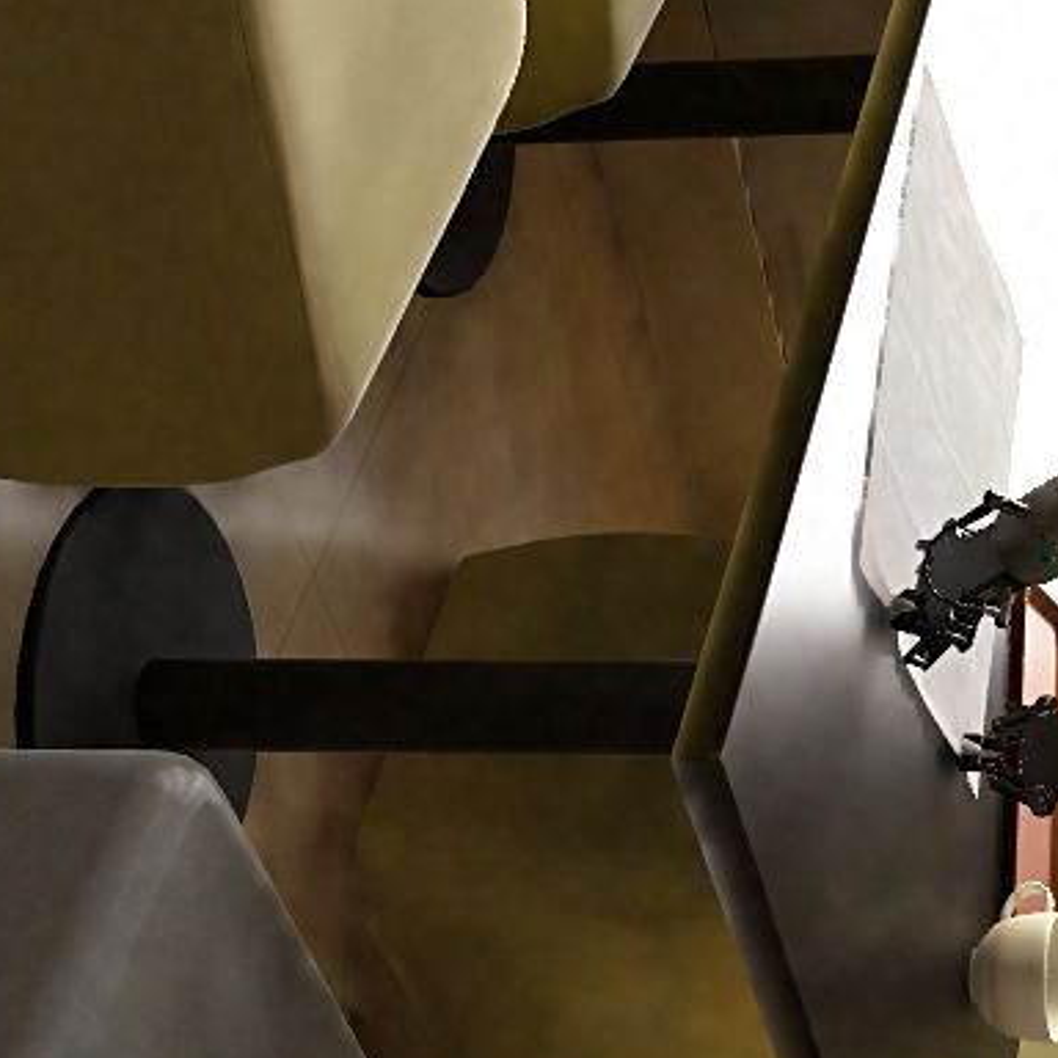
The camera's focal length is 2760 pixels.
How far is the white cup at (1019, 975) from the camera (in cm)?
230.3
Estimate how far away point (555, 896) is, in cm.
262.2
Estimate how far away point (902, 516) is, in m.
1.932
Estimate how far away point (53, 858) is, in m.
1.720
